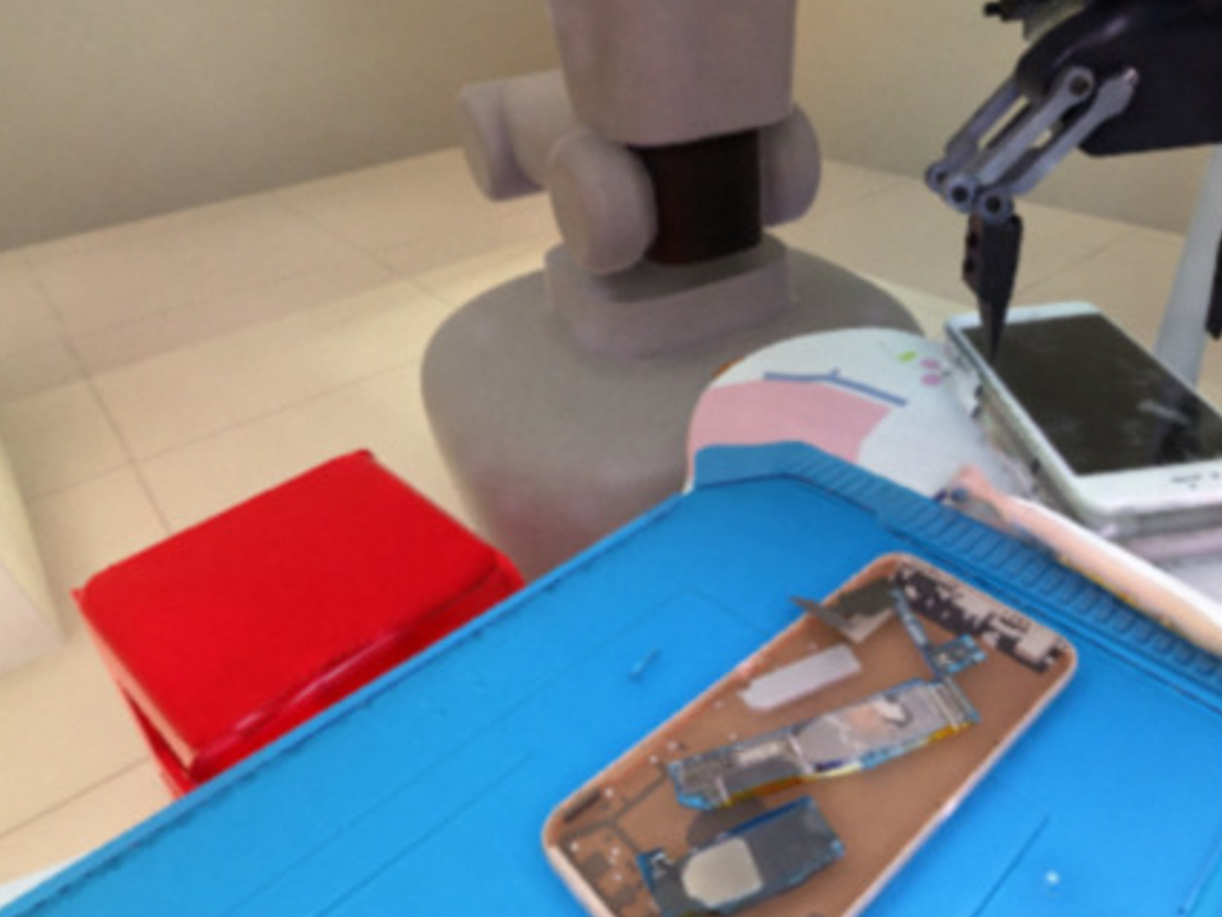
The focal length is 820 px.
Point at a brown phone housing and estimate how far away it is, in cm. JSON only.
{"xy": [592, 846], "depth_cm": 21.7}
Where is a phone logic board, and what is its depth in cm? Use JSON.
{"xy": [837, 739], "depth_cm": 23.2}
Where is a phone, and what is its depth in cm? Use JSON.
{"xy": [1050, 393], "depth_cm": 33.5}
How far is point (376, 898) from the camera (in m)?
0.21
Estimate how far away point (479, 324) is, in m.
0.95
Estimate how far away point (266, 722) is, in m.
0.49
